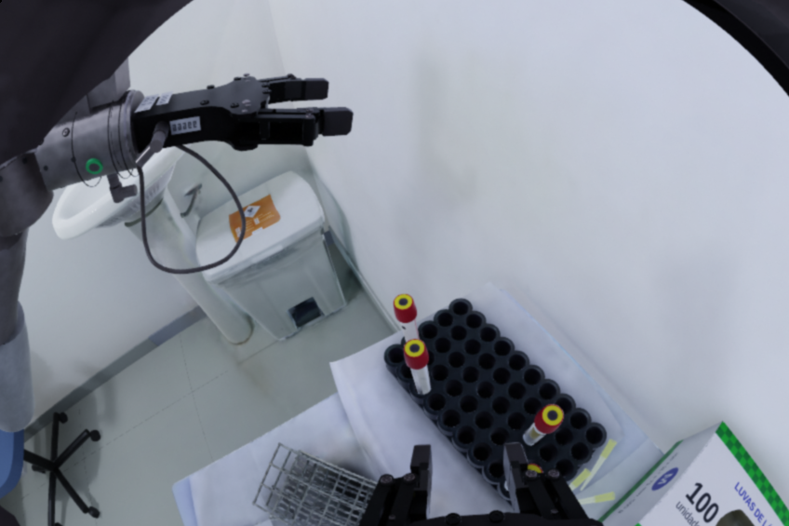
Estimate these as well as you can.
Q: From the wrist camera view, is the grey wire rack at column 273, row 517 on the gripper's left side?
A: Yep.
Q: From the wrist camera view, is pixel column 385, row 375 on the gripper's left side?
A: Yep.
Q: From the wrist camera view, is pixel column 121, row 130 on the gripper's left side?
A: Yep.
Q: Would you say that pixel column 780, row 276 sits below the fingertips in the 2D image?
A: Nope.
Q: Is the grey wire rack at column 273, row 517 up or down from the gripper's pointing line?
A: Down.
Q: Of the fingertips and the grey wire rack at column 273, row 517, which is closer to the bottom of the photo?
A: The grey wire rack at column 273, row 517.
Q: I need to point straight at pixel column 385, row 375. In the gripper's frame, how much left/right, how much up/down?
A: Left 0.065 m and down 0.020 m.
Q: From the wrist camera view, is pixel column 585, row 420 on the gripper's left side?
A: Nope.
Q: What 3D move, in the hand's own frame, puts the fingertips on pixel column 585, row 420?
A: Right 0.101 m, down 0.038 m and forward 0.085 m.
